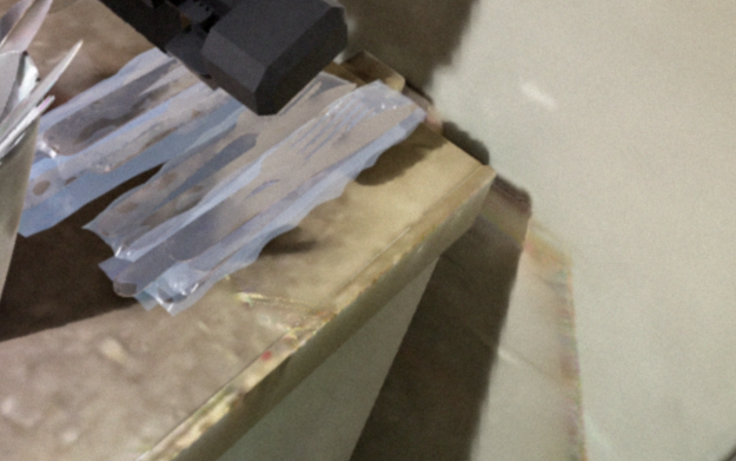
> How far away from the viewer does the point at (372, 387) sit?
Around 0.721 m.
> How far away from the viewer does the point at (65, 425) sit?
Around 0.411 m.
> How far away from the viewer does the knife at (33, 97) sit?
Around 0.355 m.
